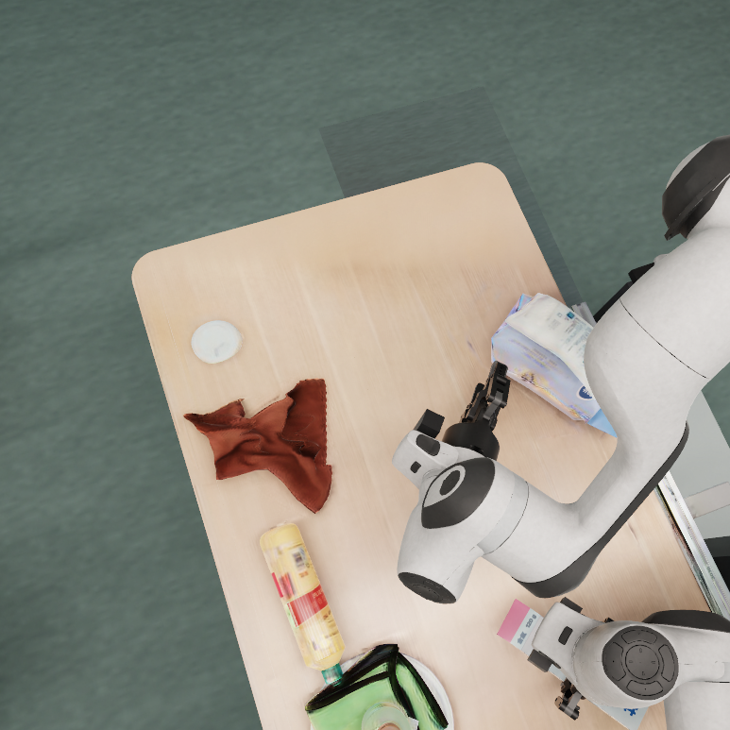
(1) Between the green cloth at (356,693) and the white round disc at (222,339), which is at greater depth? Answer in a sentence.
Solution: Comparing the green cloth at (356,693) with the white round disc at (222,339), the object at greater depth is the white round disc.
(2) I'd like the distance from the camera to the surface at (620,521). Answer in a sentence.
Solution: In this image, the depth of the surface at (620,521) is roughly 719 mm.
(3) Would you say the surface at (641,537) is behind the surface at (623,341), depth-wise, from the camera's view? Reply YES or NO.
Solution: YES
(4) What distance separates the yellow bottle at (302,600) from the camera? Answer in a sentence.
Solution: Relative to the camera, the yellow bottle at (302,600) sits at a depth of 1011 mm.
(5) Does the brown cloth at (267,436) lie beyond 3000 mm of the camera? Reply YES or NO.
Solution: NO
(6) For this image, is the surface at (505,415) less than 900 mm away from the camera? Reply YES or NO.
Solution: NO
